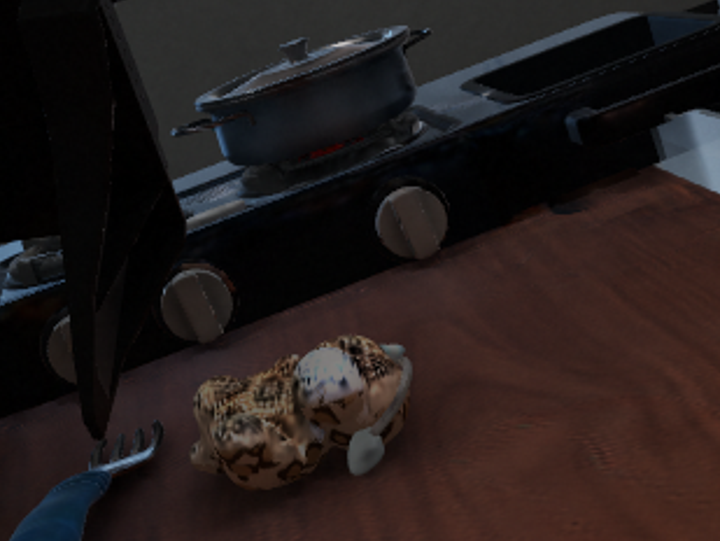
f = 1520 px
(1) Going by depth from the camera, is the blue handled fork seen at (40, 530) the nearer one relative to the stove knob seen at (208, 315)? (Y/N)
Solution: Y.
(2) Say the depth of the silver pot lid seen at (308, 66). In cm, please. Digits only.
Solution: 64.4
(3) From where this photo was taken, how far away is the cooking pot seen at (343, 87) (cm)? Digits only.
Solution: 62.9
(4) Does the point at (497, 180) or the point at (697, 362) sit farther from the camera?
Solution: point at (497, 180)
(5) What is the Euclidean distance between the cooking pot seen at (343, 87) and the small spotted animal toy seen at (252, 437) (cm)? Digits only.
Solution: 25.4
